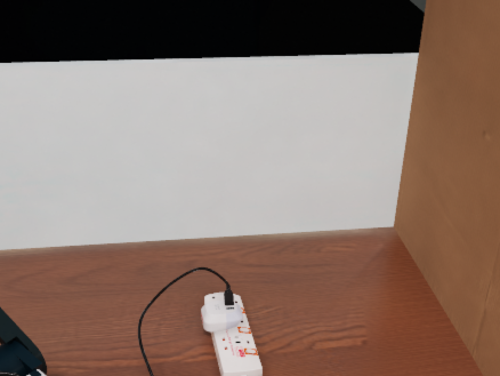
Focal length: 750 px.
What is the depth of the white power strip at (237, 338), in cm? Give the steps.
Physical span ≈ 7.0 cm
Opposite edges: (213, 346), (252, 334)
Span in the image = √((252 − 213)² + (346 − 334)²) = 41 px
Depth = focal length × physical span / span in the image = 750 × 7.0 / 41 = 128.0 cm
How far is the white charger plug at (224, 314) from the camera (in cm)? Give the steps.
Physical span ≈ 6.7 cm
Opposite edges: (202, 317), (241, 312)
Span in the image = √((241 − 202)² + (317 − 312)²) = 39 px
Depth = focal length × physical span / span in the image = 750 × 6.7 / 39 = 128.8 cm
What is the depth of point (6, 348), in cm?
89.4
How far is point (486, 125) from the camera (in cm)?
115.9
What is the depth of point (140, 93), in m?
1.35
